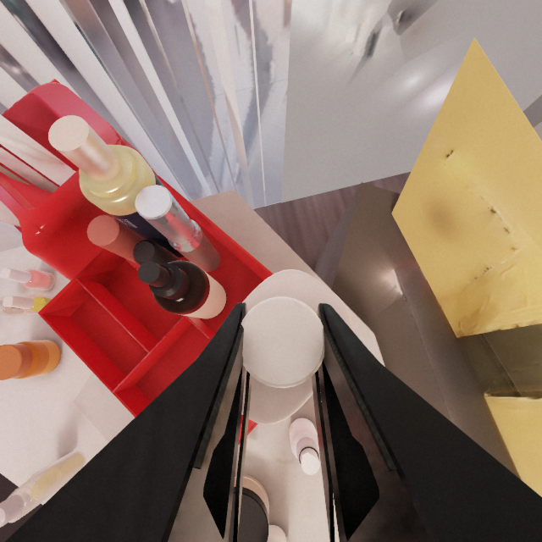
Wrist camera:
1. I need the actual distance from the dark bottle at [196, 300] to the clear capped bottle at [200, 254], not the on-screen one.
about 62 mm
2. I need the actual distance from the surface at [206, 269] to the surface at [224, 342], not the on-screen one.
about 249 mm
3. I need the actual distance from the surface at [279, 437] to the surface at [148, 301], not the on-screen one.
about 272 mm
4. I need the actual distance from the surface at [58, 434] to the surface at [143, 172], not the on-screen one.
about 442 mm
5. Which one is less deep in the scene, the surface at [143, 172] or the surface at [164, 369]?
the surface at [143, 172]
6. What's the distance to the dark bottle at [196, 300] from the camera position?
about 216 mm
7. Of the two, the clear capped bottle at [200, 254] and the surface at [206, 269], which is closest to the camera?
the clear capped bottle at [200, 254]
8. Estimate depth: the surface at [148, 301].
about 322 mm
